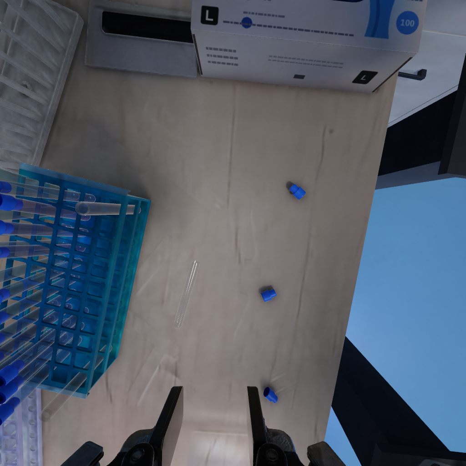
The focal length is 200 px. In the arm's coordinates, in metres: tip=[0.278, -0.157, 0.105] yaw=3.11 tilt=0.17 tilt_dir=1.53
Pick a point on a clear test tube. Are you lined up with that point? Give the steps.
Clear test tube: pixel (56, 404)
Where the gripper would land: (225, 294)
Gap right in the image: about -0.165 m
Gap up in the image: about -0.073 m
Image right, in the arm's axes = (cos(yaw), sin(yaw)) = (cos(3.11), sin(3.11)) = (-1.000, 0.032)
Image up, in the arm's axes = (-sin(yaw), cos(yaw)) = (-0.032, -1.000)
Move = gap right * image right + gap up * image up = -0.165 * (-1.000, 0.032) + (-0.073) * (-0.032, -1.000) = (0.167, 0.068) m
New position = tip + move = (0.278, -0.157) + (0.167, 0.068) = (0.445, -0.089) m
Length of the move = sqrt(0.167^2 + 0.068^2) = 0.180 m
Lined up (within 0.02 m)? 0.180 >= 0.02, so no
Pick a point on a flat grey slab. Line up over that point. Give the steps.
Flat grey slab: pixel (143, 45)
Where the gripper would land: (225, 294)
Gap right in the image: about -0.101 m
Gap up in the image: about 0.323 m
Image right, in the arm's axes = (cos(yaw), sin(yaw)) = (cos(3.11), sin(3.11)) = (-1.000, 0.032)
Image up, in the arm's axes = (-sin(yaw), cos(yaw)) = (-0.032, -1.000)
Move = gap right * image right + gap up * image up = -0.101 * (-1.000, 0.032) + 0.323 * (-0.032, -1.000) = (0.091, -0.326) m
New position = tip + move = (0.278, -0.157) + (0.091, -0.326) = (0.369, -0.483) m
Length of the move = sqrt(0.091^2 + (-0.326)^2) = 0.338 m
Lined up to begin with (within 0.02 m)? 0.338 >= 0.02, so no
